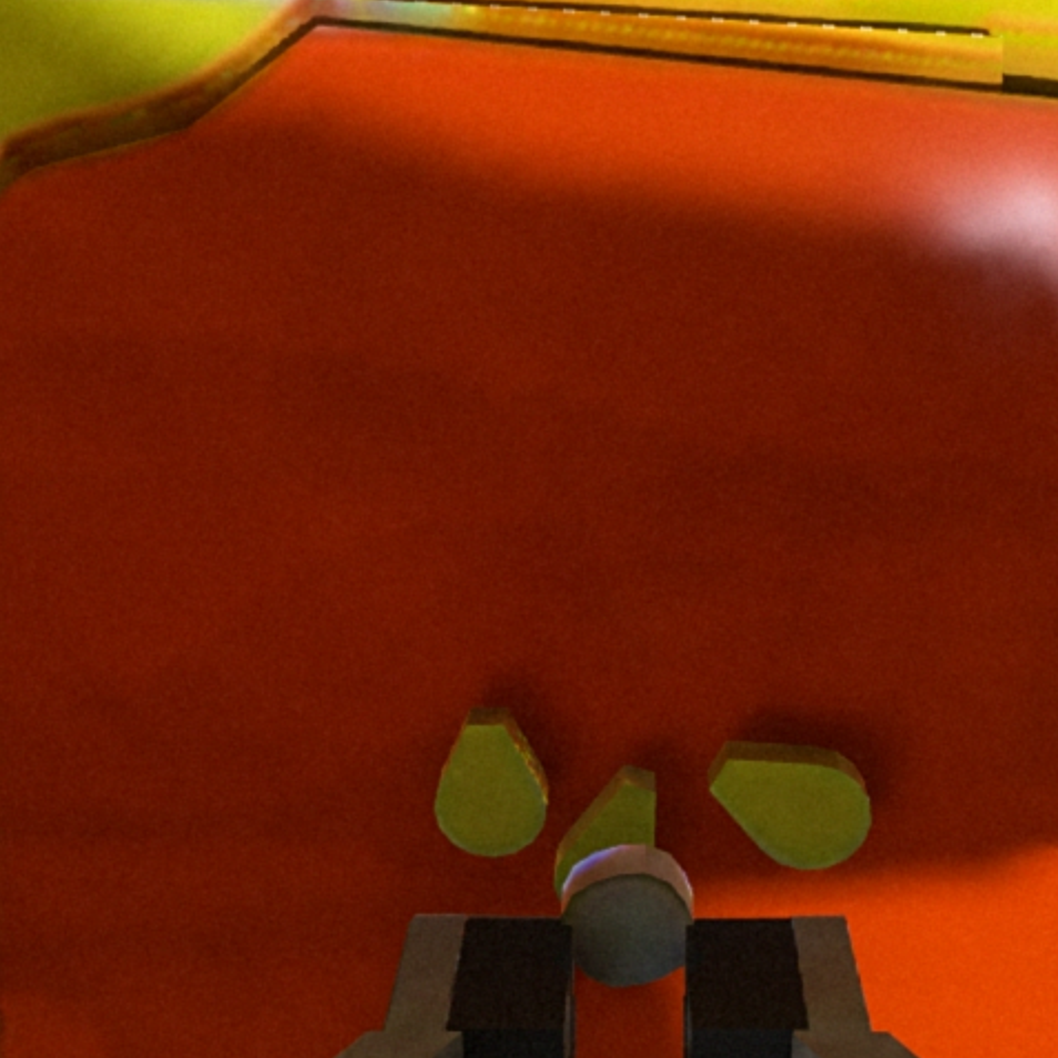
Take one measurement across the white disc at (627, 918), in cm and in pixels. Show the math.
Real size ≈ 1.3 cm
Endpoints: (627, 845), (627, 986)
Size in pixels = 986 - 845 = 141 px
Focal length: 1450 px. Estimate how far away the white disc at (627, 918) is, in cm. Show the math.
Distance from the camera = focal length · real size / size in pixels = 1450 · 1.3 / 141 = 13.4 cm
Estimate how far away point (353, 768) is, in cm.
16.3
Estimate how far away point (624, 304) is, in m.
0.146
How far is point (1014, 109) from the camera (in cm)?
14.0
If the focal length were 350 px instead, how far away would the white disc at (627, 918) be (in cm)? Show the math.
Distance from the camera = focal length · real size / size in pixels = 350 · 1.3 / 141 = 3.2 cm
